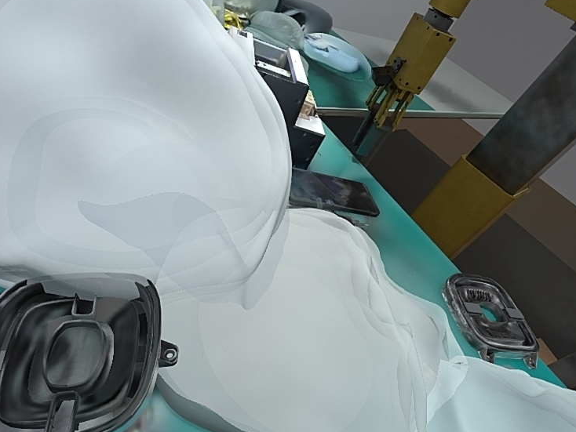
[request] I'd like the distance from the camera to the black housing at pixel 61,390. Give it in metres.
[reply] 0.239 meters
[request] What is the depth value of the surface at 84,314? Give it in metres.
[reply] 0.269 meters
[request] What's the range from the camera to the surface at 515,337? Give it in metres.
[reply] 0.523 meters
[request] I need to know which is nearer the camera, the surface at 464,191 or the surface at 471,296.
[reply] The surface at 471,296
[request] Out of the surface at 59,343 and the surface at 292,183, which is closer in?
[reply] The surface at 59,343
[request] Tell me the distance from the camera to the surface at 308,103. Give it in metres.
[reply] 0.577 meters
